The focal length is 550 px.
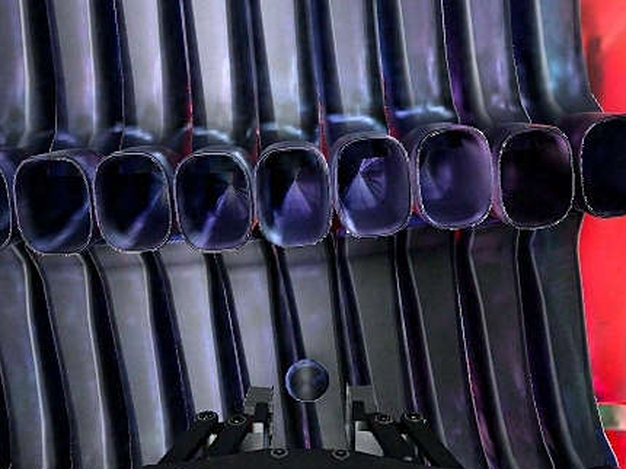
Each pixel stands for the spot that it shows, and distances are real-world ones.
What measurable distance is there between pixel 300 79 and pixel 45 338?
147 mm

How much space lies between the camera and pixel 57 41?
19.8cm

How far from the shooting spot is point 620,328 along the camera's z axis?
9.53 inches

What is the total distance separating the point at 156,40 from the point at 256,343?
0.397ft

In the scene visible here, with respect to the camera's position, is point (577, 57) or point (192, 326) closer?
point (577, 57)

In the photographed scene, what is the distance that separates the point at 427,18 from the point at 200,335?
0.485 ft

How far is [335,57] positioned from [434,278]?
0.303ft

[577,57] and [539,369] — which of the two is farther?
[539,369]

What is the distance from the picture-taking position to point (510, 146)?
18.9cm

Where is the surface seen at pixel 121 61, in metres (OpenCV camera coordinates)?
(-0.070, -0.063, 0.200)

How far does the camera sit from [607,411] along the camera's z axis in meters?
0.251

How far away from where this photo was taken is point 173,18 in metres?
0.202

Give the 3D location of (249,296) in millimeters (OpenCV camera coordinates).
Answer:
(-25, 24, 220)

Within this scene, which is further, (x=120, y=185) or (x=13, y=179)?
(x=120, y=185)

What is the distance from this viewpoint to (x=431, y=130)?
0.569ft

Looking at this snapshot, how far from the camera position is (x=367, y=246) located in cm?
21.1

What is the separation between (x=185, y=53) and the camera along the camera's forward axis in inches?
8.24
